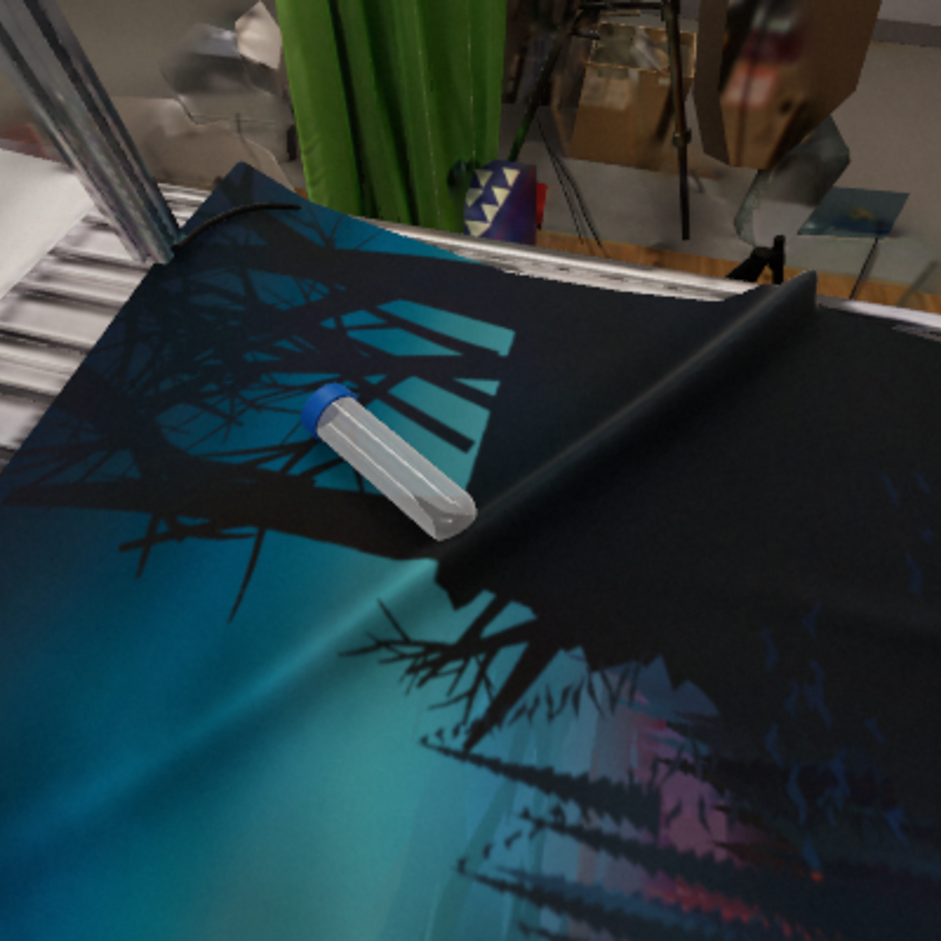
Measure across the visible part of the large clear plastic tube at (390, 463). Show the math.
Physical span ≈ 9.6 cm
Edge pixels: (327, 407), (464, 529)
Apparent span = √((464 − 327)² + (529 − 407)²) = 183 px
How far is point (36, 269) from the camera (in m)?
0.355
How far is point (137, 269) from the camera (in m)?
0.368
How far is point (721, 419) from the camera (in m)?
0.290
